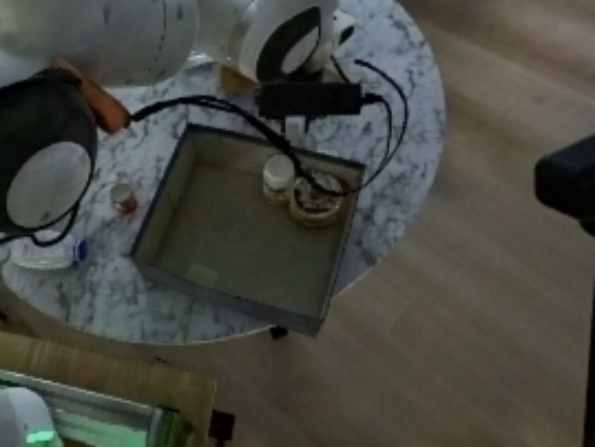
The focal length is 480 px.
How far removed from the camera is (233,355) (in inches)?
59.52

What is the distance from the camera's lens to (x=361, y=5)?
1131 mm

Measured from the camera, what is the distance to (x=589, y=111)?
78.25 inches

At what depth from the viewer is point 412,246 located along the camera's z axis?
67.68 inches

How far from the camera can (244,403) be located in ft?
4.781

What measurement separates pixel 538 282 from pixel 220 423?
1.036 m

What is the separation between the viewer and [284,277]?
85.0 cm

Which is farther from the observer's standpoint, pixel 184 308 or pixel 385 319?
pixel 385 319

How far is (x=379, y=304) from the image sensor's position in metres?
1.628

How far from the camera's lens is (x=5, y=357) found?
0.765 metres

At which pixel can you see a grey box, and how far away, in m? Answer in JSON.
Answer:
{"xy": [239, 244], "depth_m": 0.868}

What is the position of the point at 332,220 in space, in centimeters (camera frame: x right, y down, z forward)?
(4.5, -0.6, 88.6)

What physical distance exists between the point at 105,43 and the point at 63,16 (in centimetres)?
3.8

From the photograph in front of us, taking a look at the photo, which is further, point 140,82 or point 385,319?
point 385,319

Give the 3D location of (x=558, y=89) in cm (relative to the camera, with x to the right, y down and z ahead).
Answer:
(85.4, -47.4, 202.3)

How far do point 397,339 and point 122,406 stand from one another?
1.017 m

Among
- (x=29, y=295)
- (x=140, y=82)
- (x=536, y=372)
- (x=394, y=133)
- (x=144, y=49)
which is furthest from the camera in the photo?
(x=536, y=372)

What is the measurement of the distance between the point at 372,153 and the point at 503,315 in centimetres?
89.9
